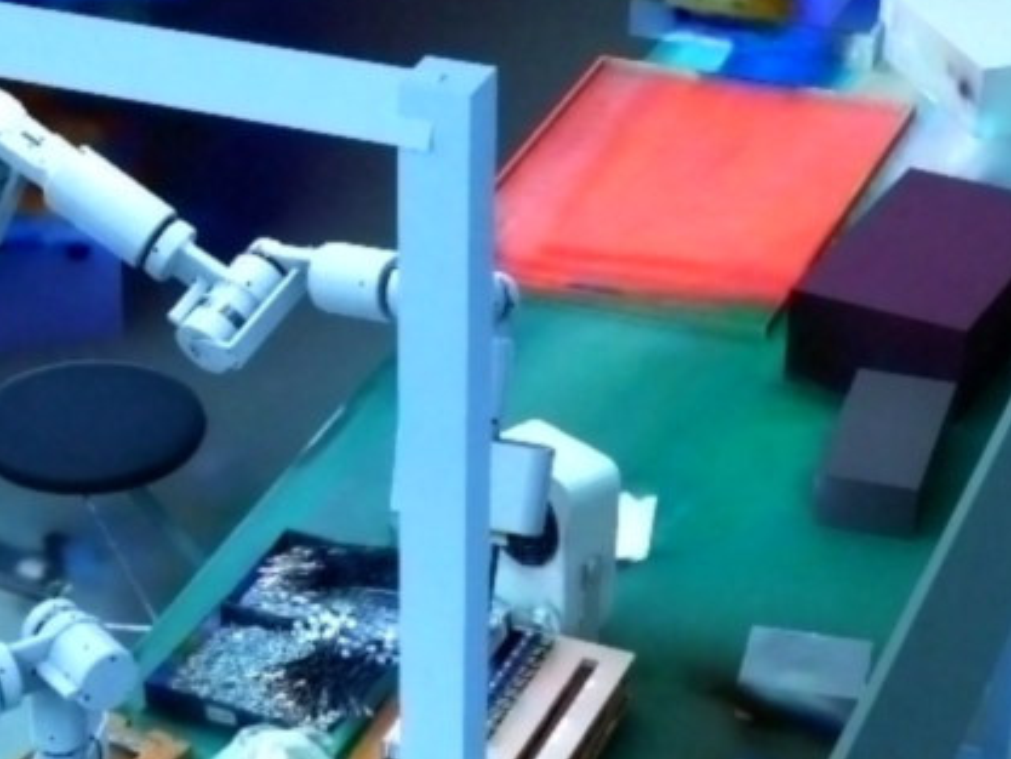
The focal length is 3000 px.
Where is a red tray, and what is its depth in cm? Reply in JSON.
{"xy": [653, 185], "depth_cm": 424.8}
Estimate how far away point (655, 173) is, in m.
4.281
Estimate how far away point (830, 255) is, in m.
3.790
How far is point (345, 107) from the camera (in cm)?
141.2
